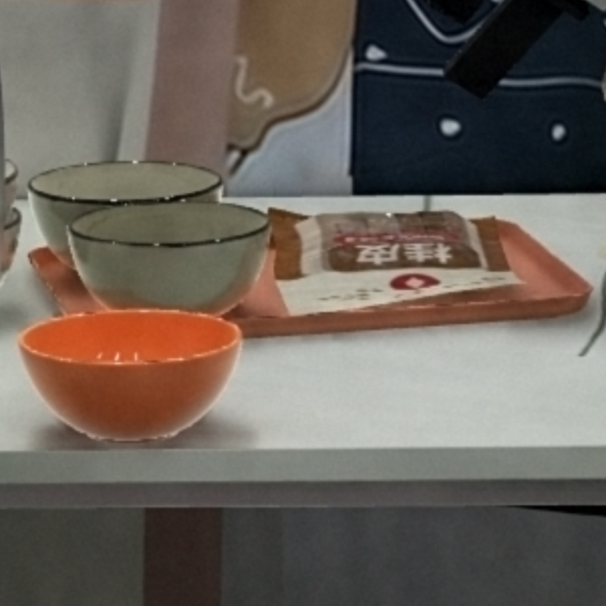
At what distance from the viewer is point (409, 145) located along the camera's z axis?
277.2cm

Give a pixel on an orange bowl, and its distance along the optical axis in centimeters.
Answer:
(127, 361), 224.8 centimeters

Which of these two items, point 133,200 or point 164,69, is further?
point 164,69

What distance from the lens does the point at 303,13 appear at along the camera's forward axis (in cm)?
274.5

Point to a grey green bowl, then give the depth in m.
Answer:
(206,260), 2.367 m

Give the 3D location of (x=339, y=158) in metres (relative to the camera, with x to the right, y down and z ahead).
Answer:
(0.023, -0.093, 2.770)

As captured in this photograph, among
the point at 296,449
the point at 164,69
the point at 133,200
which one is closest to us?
the point at 296,449

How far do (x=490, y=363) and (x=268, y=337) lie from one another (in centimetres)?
13.8

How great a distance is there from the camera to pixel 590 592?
9.324ft

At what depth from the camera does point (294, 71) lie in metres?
2.754

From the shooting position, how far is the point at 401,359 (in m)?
2.347

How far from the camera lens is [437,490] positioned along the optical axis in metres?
2.255

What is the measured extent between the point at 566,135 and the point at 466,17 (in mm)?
294

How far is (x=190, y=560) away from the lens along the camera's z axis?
2834 millimetres

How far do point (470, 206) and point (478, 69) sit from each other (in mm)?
327

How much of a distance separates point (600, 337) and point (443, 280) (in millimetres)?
131

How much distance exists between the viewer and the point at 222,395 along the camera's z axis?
2278 millimetres

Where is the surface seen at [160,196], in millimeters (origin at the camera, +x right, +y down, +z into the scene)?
(-85, -64, 2573)

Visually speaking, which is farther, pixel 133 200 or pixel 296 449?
pixel 133 200

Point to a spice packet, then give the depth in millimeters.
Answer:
(405, 256), 2505 millimeters
